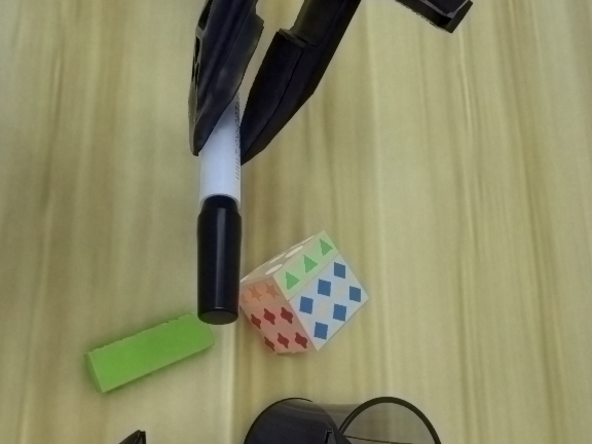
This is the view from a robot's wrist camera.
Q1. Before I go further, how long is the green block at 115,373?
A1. Based on the photo, the length of the green block at 115,373 is estimated at 7.4 centimeters.

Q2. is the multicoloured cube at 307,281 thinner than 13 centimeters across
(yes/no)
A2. yes

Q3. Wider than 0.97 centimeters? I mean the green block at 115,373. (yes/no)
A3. yes

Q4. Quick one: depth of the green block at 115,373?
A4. The green block at 115,373 is at a depth of 27.2 centimeters.

